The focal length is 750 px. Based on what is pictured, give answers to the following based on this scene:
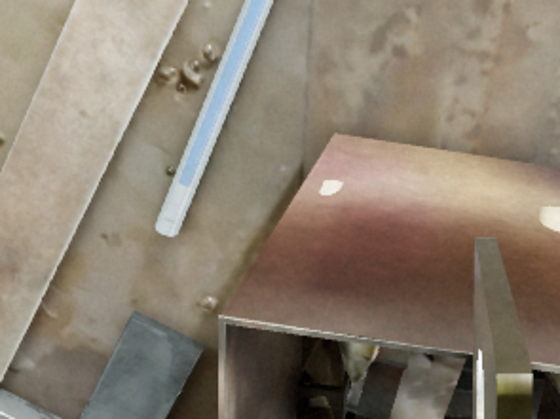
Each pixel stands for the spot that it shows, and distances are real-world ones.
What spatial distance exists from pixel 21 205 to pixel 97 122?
0.057 metres

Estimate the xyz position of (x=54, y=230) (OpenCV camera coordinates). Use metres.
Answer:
(-0.099, 0.010, 0.372)

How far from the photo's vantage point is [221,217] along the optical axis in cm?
35.6

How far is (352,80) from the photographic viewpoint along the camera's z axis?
0.317 metres

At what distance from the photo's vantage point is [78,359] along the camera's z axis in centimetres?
40.7

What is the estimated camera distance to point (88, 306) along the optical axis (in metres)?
0.392

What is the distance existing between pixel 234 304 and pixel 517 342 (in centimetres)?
13.2

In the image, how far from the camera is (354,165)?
11.43 inches

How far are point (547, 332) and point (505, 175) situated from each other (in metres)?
0.120

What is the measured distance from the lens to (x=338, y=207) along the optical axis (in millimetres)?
252

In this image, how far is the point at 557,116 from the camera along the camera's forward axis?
30.0cm

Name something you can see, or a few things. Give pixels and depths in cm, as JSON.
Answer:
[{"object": "pen", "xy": [226, 82], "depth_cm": 32.0}]

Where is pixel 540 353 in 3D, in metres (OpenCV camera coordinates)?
(0.064, 0.036, 0.175)

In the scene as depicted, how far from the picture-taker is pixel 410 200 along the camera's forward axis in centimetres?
26.2

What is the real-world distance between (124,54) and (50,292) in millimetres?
130
